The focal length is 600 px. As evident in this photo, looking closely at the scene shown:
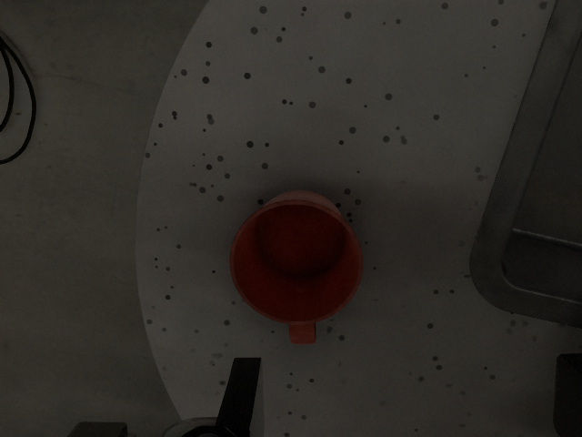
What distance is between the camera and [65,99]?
2.788ft

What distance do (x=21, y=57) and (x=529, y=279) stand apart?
770mm

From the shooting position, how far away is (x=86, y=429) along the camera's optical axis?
0.350 ft

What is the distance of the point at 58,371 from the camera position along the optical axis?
3.246 feet

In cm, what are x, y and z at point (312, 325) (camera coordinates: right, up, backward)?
(1.0, -4.8, -27.0)

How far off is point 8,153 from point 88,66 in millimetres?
182

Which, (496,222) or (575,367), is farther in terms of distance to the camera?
(496,222)

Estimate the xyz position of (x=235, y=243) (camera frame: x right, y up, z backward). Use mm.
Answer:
(-24, -11, -255)

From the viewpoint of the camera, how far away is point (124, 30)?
0.816 meters

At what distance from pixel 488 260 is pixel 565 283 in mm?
50

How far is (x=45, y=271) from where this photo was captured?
93.5 centimetres

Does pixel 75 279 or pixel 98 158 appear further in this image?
pixel 75 279

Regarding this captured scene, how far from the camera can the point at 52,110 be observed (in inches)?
33.69

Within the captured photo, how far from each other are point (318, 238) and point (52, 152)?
695mm

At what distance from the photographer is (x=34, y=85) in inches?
33.32

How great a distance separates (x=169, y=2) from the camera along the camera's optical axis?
80.1 cm

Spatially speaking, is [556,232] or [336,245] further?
[556,232]
